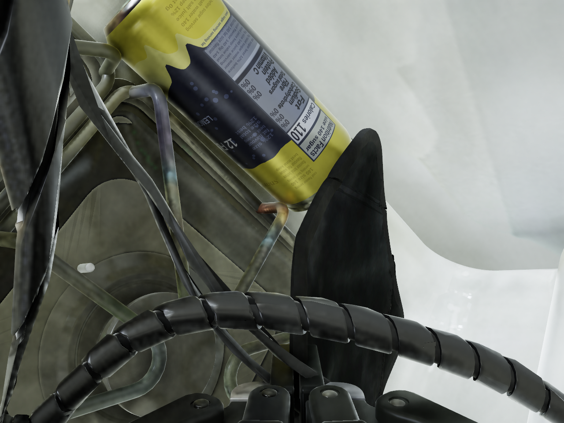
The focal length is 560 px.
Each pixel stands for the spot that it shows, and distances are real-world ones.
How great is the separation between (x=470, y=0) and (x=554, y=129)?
0.360 ft

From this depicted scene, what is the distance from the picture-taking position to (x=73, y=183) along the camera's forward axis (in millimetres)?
290

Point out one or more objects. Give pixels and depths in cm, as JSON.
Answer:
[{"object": "grate", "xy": [157, 97], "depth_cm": 27.3}]

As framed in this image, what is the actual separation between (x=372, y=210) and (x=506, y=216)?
0.681 ft

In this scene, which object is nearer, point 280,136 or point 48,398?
point 48,398

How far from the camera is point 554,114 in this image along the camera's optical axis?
0.363 m

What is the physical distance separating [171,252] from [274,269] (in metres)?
0.202

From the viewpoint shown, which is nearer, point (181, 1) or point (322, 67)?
point (181, 1)

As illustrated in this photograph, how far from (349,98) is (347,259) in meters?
0.196

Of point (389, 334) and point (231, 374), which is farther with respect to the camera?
point (231, 374)

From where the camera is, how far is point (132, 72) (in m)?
0.307

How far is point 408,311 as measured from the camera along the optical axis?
16.60 inches

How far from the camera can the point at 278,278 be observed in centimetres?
36.8

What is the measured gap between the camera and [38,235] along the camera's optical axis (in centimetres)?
6.4

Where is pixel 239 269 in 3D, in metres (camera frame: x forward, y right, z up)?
(0.357, -0.027, -0.037)

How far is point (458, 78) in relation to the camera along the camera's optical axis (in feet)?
1.229

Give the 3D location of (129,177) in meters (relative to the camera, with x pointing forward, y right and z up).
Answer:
(0.316, -0.086, 0.019)

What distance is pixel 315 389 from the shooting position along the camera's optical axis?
159 mm
